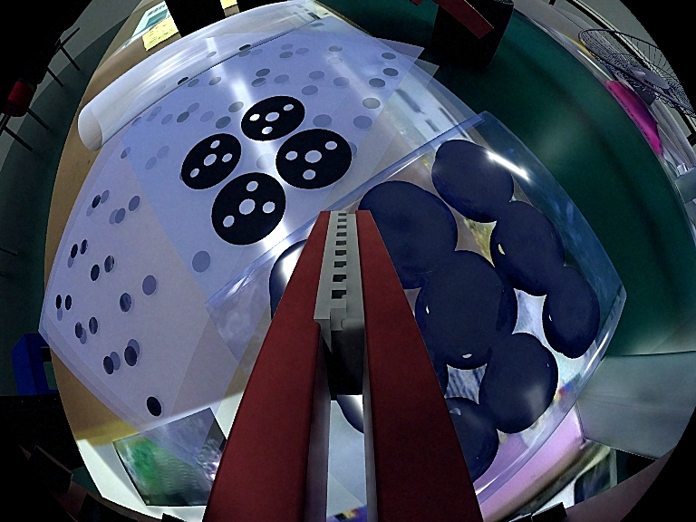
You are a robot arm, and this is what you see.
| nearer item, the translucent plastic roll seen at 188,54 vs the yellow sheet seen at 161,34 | translucent plastic roll |
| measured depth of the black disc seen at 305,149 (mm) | 149 |
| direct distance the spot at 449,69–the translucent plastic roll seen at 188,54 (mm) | 246 |
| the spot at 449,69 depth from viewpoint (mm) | 191 |
